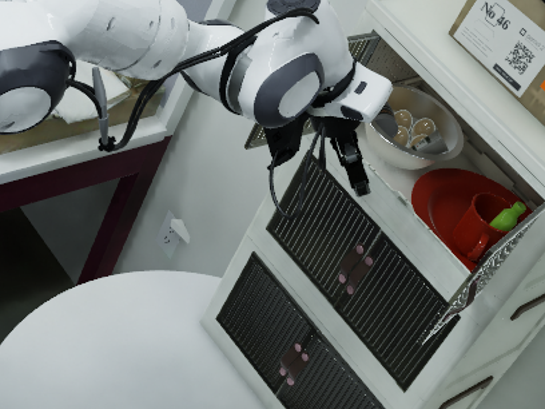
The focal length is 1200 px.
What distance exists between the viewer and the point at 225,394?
2.286 meters

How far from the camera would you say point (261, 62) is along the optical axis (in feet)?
4.835

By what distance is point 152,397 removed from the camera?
7.275 ft

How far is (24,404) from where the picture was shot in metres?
2.102

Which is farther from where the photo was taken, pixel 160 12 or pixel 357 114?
pixel 357 114

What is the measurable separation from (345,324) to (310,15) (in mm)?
767

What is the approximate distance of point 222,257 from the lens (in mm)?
2824

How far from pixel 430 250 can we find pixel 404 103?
335mm

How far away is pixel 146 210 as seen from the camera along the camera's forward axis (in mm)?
3004

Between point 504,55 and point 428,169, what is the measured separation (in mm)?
335

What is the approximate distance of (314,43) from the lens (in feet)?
4.887

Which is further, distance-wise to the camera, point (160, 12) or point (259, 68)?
point (259, 68)

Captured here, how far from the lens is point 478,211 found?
77.99 inches

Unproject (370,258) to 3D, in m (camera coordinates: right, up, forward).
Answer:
(0.163, -0.090, 1.997)

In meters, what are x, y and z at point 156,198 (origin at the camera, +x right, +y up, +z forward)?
(-0.285, 0.015, 2.960)

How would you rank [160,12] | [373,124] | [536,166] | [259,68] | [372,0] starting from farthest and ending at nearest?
[373,124], [372,0], [536,166], [259,68], [160,12]

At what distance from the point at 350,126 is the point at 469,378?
65.1 centimetres
